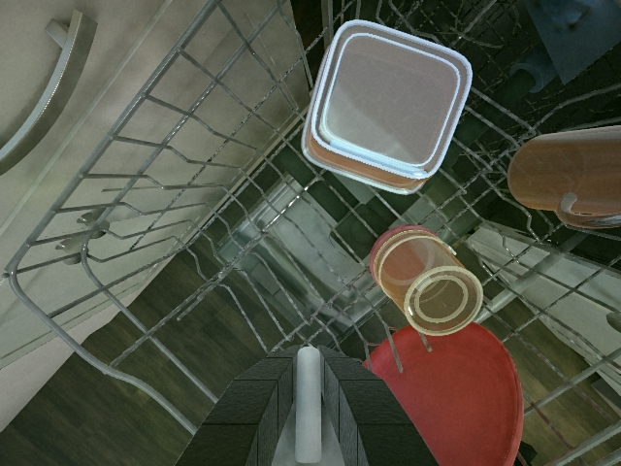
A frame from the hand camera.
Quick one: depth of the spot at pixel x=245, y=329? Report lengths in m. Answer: 1.056
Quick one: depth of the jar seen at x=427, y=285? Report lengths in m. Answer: 0.227
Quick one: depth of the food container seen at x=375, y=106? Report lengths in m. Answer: 0.209
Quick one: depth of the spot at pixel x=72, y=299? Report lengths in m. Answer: 0.566
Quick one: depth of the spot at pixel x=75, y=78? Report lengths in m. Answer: 0.191
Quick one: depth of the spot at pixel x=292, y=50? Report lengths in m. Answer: 0.460
